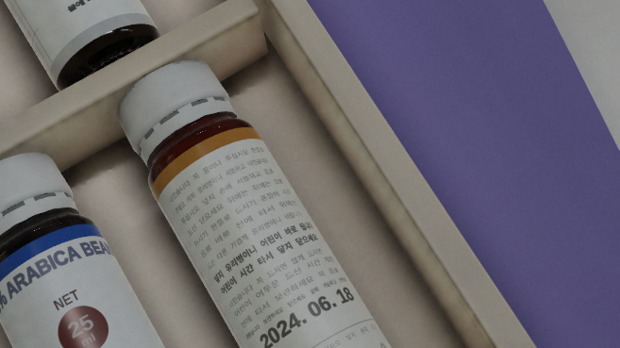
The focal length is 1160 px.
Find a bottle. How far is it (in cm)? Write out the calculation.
Location: (281, 262)
Edge pixels: (219, 311), (328, 245)
Apparent size = sqrt((328 - 219)^2 + (311 - 245)^2) = 127 px
Physical size: about 2.4 cm
Depth = focal length * physical size / apparent size = 1160 * 2.4 / 127 = 21.9 cm
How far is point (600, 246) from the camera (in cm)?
23.9
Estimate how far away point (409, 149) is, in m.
0.25
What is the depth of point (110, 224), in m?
0.24
